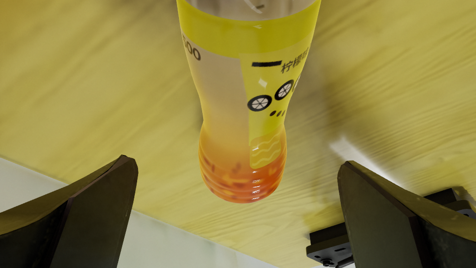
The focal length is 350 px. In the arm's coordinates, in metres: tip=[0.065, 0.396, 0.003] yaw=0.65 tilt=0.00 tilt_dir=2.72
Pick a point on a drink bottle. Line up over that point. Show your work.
Drink bottle: at (249, 160)
Where the gripper would land: (237, 86)
Gap right in the image ≈ 0.010 m
Gap up in the image ≈ -0.070 m
Image right, in the arm's axes = (cos(yaw), sin(yaw)) = (cos(0.65), sin(0.65)) = (0.796, 0.605)
Image up, in the arm's axes = (-sin(yaw), cos(yaw)) = (-0.605, 0.796)
Move = gap right × image right + gap up × image up = 0.010 × (0.796, 0.605) + (-0.070) × (-0.605, 0.796) = (0.050, -0.050) m
Goal = tip + move = (0.065, 0.396) + (0.050, -0.050) = (0.115, 0.346) m
Distance to move = √(0.050² + (-0.050)²) = 0.071 m
Lined up already (within 0.02 m)? 0.071 ≥ 0.02, so no
